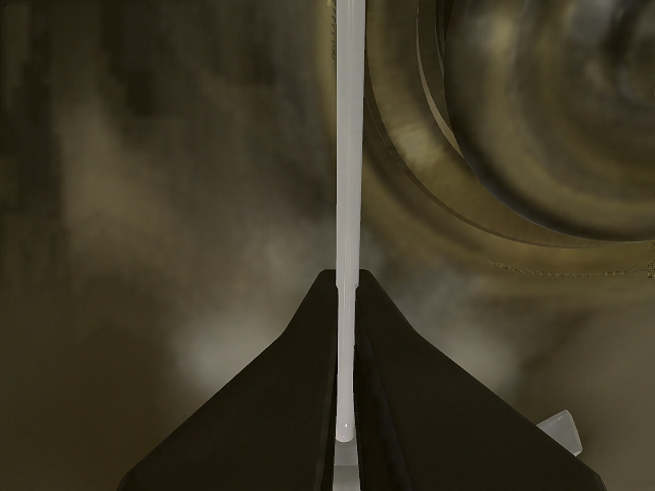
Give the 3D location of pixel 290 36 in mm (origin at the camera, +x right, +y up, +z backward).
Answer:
(-7, 37, -127)

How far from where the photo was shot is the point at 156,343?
168 mm

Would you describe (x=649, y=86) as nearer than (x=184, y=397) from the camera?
Yes

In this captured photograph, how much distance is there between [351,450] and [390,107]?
0.232ft

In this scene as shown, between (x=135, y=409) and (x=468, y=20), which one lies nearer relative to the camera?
(x=468, y=20)

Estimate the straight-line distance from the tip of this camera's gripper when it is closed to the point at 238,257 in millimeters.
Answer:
26

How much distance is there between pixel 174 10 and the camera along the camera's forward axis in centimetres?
12.0

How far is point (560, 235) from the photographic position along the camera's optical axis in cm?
16.6

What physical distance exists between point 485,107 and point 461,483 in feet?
0.240

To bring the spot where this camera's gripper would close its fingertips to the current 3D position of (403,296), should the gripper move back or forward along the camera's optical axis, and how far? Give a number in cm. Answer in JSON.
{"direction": "forward", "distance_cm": 2.3}

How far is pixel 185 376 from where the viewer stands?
17.7 cm

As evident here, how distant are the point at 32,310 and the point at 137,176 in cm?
4.0

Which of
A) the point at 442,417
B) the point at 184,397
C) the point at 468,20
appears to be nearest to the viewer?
the point at 442,417

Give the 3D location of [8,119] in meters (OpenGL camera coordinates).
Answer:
(-0.055, 0.022, -0.125)

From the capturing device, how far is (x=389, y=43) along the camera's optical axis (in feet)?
0.439

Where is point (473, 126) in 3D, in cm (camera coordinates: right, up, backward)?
(2.5, 2.1, -12.7)

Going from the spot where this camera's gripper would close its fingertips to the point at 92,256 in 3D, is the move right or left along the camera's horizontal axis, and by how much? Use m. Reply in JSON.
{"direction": "left", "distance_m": 0.052}

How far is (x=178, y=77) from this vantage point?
0.128 m

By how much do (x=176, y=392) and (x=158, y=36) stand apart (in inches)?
3.64

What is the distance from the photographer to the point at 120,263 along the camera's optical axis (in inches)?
5.98

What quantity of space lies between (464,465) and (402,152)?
86 mm

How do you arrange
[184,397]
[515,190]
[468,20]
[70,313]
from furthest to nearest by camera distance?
1. [184,397]
2. [70,313]
3. [515,190]
4. [468,20]

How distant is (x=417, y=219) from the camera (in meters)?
0.157

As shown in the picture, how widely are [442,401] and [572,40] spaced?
2.80 inches

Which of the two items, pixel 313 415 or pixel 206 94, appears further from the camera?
pixel 206 94

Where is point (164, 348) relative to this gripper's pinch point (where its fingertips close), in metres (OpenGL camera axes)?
(-0.041, -0.014, -0.024)

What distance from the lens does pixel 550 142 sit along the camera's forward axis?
135mm
